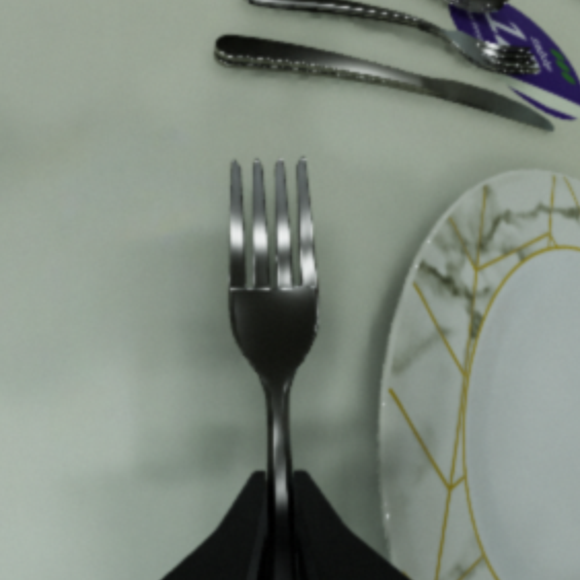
jaw tip to the metal fork near (x=480, y=56) distance (centimetres) ... 26.4
fingers-to-silver knife near (x=276, y=52) vertical offset, tool frame (centimetres; count up as positive) ... 12.5
forward gripper travel left to the silver knife near (x=276, y=52) (centimetres) ... 12.7
